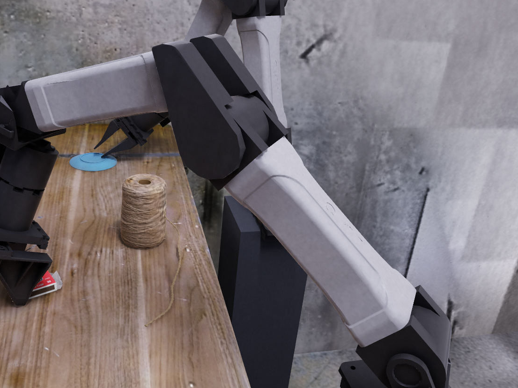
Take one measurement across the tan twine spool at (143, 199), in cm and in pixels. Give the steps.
Actual span ≈ 11.8 cm
Edges: (142, 248), (144, 173)
Span in the image = √((144 − 142)² + (248 − 173)²) = 75 px
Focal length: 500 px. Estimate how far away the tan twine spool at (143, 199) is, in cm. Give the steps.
Distance = focal length × actual span ÷ span in the image = 500 × 11.8 ÷ 75 = 78.7 cm
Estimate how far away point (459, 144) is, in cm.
159.3
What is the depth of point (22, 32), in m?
1.177
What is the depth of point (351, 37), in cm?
136.4
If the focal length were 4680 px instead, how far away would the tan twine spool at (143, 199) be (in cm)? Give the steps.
Distance = focal length × actual span ÷ span in the image = 4680 × 11.8 ÷ 75 = 736.3 cm
